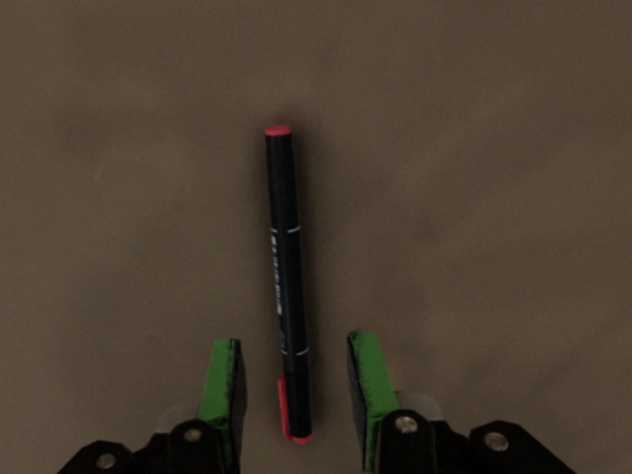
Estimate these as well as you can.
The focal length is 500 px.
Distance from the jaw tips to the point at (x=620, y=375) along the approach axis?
It's 0.040 metres.

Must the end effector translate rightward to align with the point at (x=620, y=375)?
Yes.

